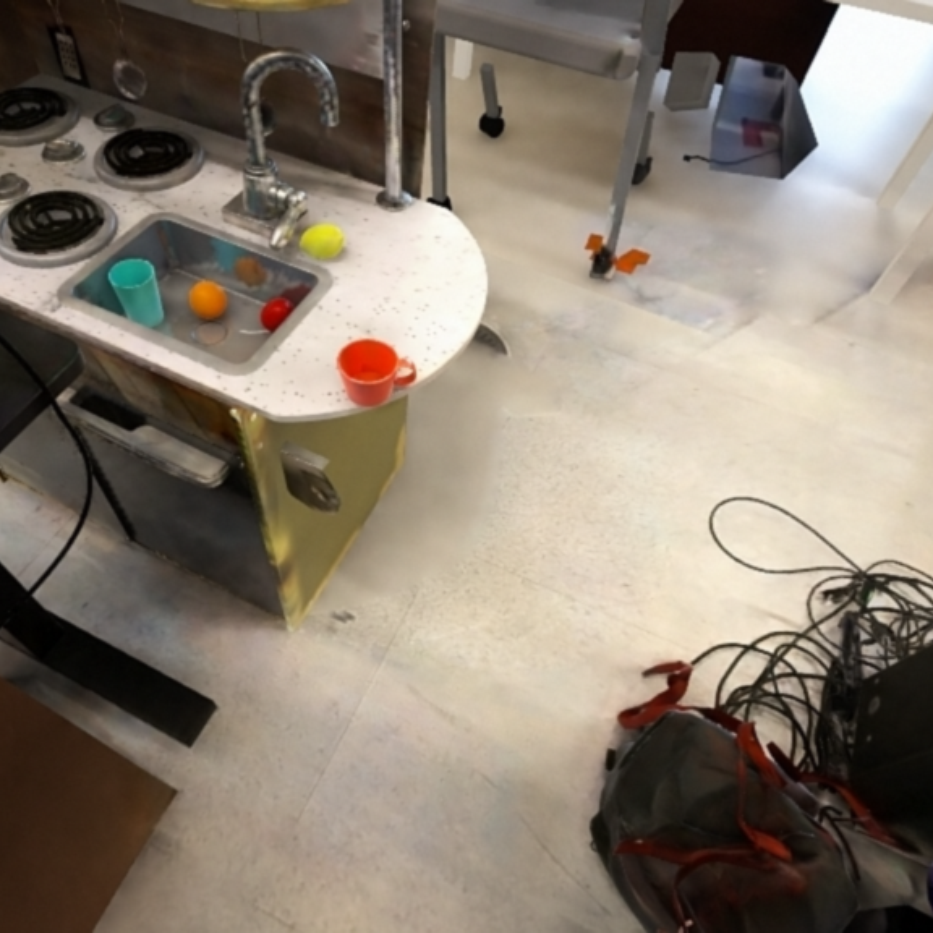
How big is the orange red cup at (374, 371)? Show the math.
Real span: about 6.1 cm
Endpoints: (353, 342), (390, 393)
Span in pixels = sqrt((390 - 353)^2 + (393 - 342)^2) = 63 px
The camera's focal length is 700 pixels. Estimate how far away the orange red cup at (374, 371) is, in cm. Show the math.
Distance = focal length * real span / span in pixels = 700 * 6.1 / 63 = 67.8 cm
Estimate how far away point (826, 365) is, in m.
1.551
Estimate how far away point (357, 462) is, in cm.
107.3
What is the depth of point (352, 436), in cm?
100.5
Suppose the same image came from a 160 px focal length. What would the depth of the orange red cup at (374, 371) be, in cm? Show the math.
Distance = focal length * real span / span in pixels = 160 * 6.1 / 63 = 15.5 cm
